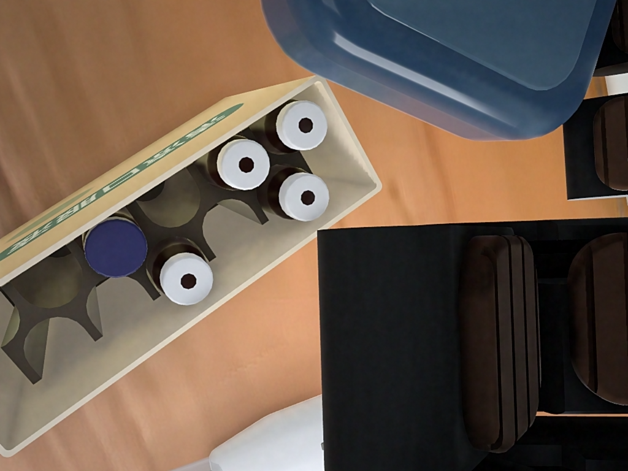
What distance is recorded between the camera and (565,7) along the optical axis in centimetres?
10.5

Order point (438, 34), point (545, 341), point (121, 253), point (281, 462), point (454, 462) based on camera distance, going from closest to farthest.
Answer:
point (454, 462) < point (545, 341) < point (438, 34) < point (121, 253) < point (281, 462)

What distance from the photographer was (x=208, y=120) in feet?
0.569

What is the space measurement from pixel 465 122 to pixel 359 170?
42mm

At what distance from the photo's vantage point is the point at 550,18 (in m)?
0.104

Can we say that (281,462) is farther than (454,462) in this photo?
Yes

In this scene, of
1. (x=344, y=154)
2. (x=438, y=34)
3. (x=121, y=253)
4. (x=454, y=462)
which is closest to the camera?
(x=454, y=462)

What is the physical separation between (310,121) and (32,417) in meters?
0.090

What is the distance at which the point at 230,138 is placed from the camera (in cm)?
13.9

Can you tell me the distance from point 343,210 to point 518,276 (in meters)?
0.091

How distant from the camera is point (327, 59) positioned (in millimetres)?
98

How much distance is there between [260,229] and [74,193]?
7.3 cm

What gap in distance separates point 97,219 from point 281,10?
0.056 m

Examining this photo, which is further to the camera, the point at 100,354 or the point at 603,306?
the point at 100,354

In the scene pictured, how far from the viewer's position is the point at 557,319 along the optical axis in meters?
0.064

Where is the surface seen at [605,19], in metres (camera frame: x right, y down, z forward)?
(0.053, -0.039, 0.110)

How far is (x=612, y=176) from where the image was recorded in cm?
11.4

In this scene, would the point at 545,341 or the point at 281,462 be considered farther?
the point at 281,462

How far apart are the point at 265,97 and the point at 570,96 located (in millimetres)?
71

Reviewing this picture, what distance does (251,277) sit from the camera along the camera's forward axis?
0.135 meters

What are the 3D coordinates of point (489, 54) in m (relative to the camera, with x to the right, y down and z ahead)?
(0.029, -0.030, 0.101)

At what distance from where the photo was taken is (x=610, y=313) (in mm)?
61

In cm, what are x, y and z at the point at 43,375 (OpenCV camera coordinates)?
(-6.9, 3.5, 15.2)
